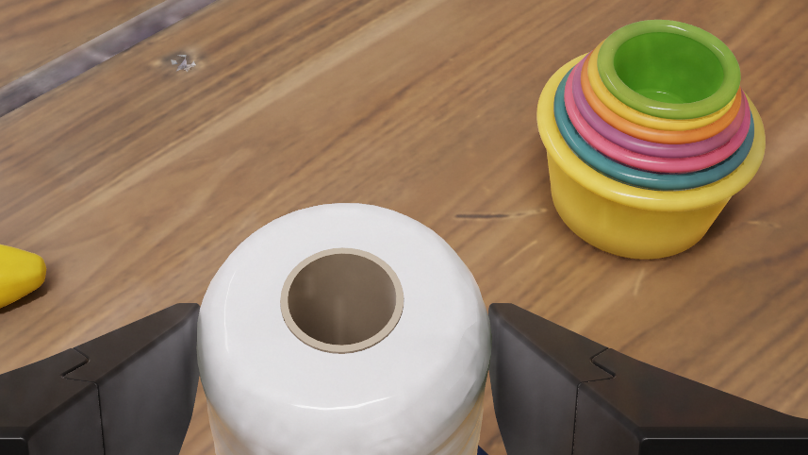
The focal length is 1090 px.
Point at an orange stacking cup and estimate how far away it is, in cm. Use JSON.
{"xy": [721, 126], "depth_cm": 39.3}
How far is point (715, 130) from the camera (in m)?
0.392
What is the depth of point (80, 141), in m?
0.484
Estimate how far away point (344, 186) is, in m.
0.463
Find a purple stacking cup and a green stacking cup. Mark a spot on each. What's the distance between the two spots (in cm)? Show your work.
Purple stacking cup: pixel (640, 144), depth ≈ 39.2 cm
Green stacking cup: pixel (674, 51), depth ≈ 42.1 cm
Difference in the image plane ≈ 4.0 cm
Depth difference = 42.1 - 39.2 = 2.9 cm
Total distance = √(difference in the image plane² + depth difference²) = √(4.0² + 2.9²) = 4.9 cm
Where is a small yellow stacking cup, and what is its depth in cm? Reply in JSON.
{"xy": [596, 80], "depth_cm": 40.4}
